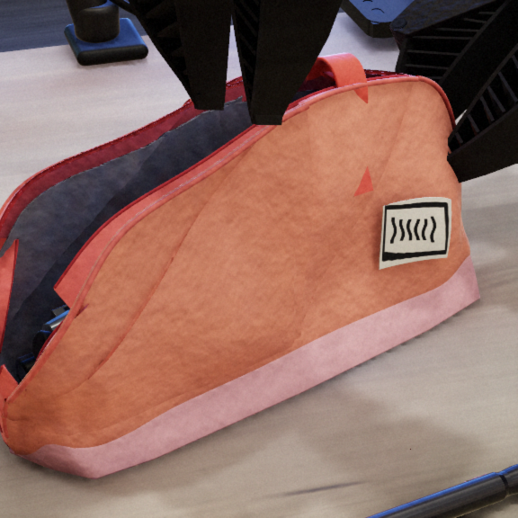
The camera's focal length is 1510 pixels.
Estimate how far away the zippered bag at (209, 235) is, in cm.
58.5
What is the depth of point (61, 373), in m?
0.52
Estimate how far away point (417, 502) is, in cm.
51.6
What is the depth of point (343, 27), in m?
0.93
